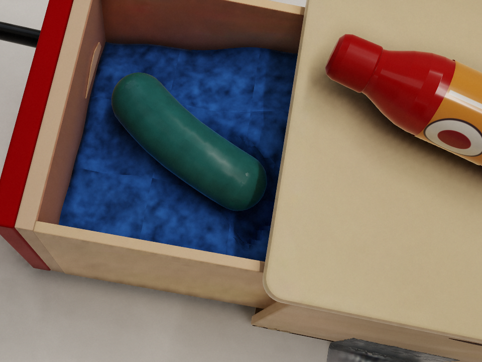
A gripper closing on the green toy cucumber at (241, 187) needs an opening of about 0.023 meters.
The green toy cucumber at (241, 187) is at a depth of 0.247 meters.
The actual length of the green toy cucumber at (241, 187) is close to 0.074 meters.
